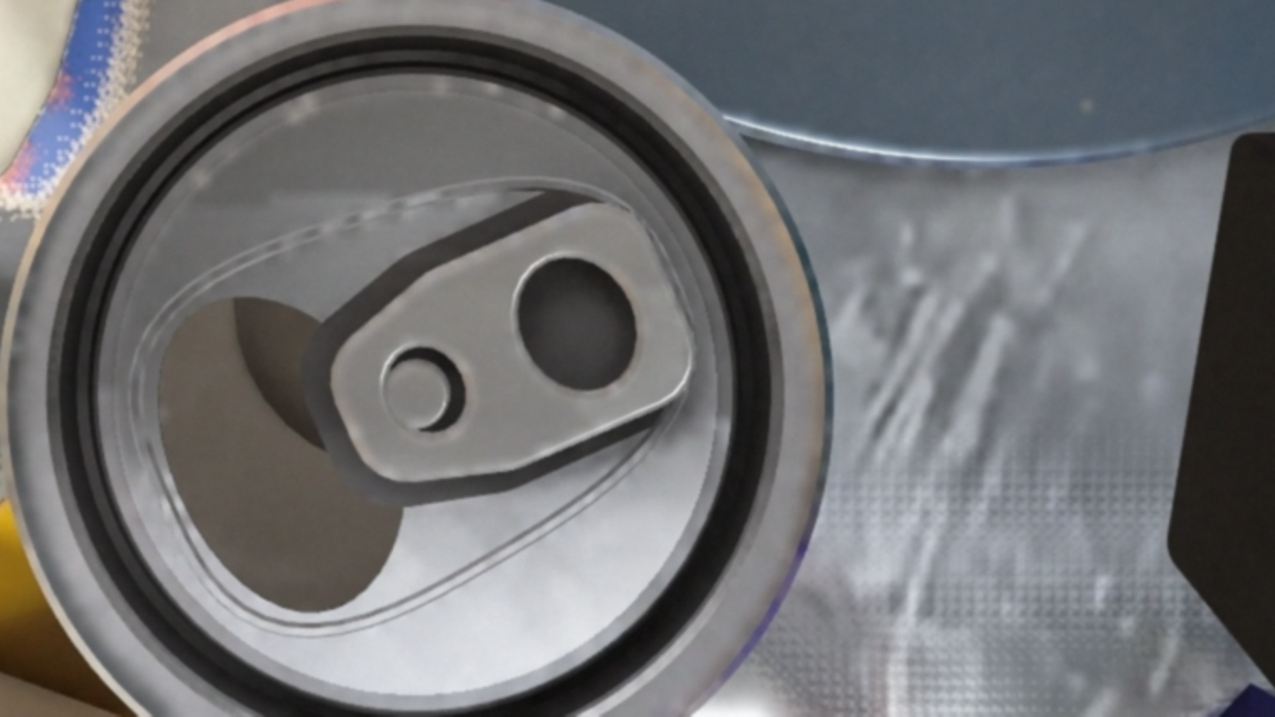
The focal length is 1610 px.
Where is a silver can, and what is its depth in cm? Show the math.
Location: (494, 334)
Edge pixels: (0, 349), (831, 349)
Apparent size = 831 - 0 = 831 px
Actual size: about 5.1 cm
Distance from the camera = focal length * actual size / apparent size = 1610 * 5.1 / 831 = 9.9 cm
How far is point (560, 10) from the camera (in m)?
0.098
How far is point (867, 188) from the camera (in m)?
0.234
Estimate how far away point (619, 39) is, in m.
0.098
